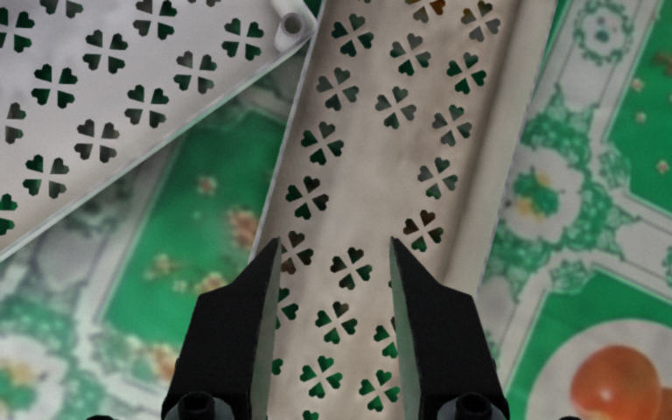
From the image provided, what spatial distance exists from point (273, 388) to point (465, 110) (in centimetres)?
16.0

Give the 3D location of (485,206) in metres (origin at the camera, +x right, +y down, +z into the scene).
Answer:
(0.068, -0.002, 0.298)

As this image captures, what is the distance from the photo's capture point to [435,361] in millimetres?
106

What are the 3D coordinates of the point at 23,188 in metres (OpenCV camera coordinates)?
(-0.135, -0.009, 0.284)

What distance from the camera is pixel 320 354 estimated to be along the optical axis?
0.31 metres

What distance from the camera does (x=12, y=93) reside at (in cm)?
28.2

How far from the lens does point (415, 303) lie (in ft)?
0.39

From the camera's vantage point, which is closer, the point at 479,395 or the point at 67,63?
the point at 479,395

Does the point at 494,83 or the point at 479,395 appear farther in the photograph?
the point at 494,83

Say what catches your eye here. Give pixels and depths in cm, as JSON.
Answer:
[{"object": "large perforated tray", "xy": [202, 21], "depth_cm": 29.6}]

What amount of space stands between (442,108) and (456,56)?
26mm

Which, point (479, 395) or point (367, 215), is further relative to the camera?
point (367, 215)

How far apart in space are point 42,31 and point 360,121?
0.474 ft

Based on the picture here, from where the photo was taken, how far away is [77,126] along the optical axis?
11.30 inches

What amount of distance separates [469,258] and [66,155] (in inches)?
7.26

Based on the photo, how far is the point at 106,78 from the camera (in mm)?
289

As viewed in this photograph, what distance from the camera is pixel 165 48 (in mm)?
293

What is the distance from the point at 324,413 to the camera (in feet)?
1.01
